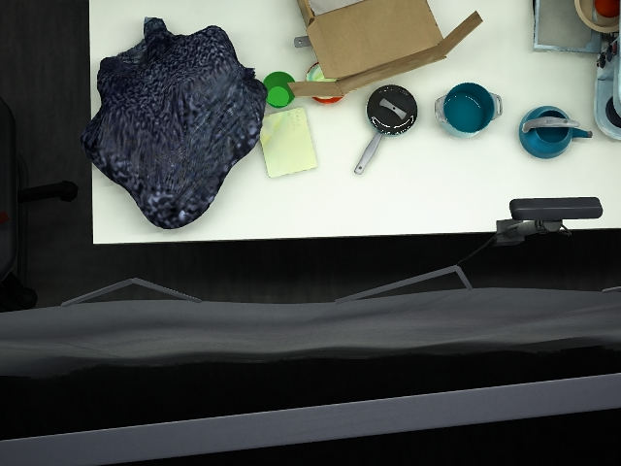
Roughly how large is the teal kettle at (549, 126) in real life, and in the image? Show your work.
True size ≈ 11.7 cm
Endpoints: (538, 106), (564, 152)
Size in pixels = √((564 - 538)² + (152 - 106)²) = 53 px
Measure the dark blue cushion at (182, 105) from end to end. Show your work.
True size ≈ 37.6 cm
Endpoints: (109, 178), (236, 54)
Size in pixels = √((236 - 109)² + (178 - 54)²) = 177 px
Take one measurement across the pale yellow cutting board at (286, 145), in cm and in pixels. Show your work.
True size ≈ 13.8 cm
Endpoints: (279, 112), (293, 172)
Size in pixels = √((293 - 279)² + (172 - 112)²) = 62 px
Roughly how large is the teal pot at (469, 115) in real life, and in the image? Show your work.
True size ≈ 13.0 cm
Endpoints: (442, 127), (490, 92)
Size in pixels = √((490 - 442)² + (127 - 92)²) = 59 px
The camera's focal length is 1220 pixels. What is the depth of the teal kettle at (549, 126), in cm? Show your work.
Depth = focal length · true size / size in pixels = 1220 · 11.7 / 53 = 269.3 cm
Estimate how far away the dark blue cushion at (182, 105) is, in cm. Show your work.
Depth = focal length · true size / size in pixels = 1220 · 37.6 / 177 = 259.2 cm
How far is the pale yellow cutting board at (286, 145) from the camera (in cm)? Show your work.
Depth = focal length · true size / size in pixels = 1220 · 13.8 / 62 = 271.5 cm
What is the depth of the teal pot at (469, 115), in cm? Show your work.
Depth = focal length · true size / size in pixels = 1220 · 13.0 / 59 = 268.8 cm
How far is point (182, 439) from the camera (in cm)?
91.7
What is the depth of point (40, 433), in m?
3.37
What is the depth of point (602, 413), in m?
3.46
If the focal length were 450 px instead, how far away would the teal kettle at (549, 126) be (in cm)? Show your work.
Depth = focal length · true size / size in pixels = 450 · 11.7 / 53 = 99.3 cm
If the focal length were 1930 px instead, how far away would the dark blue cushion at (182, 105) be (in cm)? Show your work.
Depth = focal length · true size / size in pixels = 1930 · 37.6 / 177 = 410.0 cm
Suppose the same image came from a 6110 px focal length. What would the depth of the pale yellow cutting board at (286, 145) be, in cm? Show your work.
Depth = focal length · true size / size in pixels = 6110 · 13.8 / 62 = 1360.0 cm
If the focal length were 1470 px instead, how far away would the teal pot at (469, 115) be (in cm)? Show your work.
Depth = focal length · true size / size in pixels = 1470 · 13.0 / 59 = 323.9 cm
